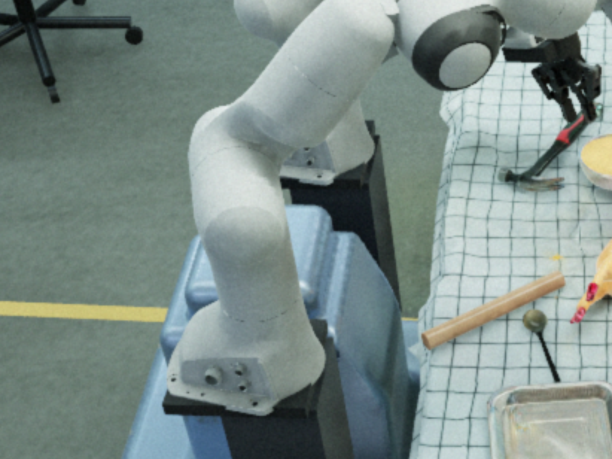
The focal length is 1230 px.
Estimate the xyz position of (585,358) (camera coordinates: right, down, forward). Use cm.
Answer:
(39.6, 18.3, 172.6)

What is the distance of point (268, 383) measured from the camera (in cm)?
170.6

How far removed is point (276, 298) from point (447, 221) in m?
0.449

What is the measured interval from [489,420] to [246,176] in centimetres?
47.4

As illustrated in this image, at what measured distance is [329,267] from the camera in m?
2.004

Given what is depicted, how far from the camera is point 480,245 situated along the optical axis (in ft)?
6.361

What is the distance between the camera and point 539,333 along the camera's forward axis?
5.795 feet

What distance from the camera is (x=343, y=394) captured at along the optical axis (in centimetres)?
191.6

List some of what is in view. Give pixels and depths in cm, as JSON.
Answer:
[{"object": "wooden rolling pin", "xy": [496, 304], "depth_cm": 180.1}]

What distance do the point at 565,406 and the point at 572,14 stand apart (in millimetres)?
538

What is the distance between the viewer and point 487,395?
5.587 ft

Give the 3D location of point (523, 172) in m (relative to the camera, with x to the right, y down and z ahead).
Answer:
(0.368, -0.096, 2.062)

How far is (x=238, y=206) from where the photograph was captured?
4.808 feet

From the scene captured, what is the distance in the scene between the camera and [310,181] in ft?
6.873
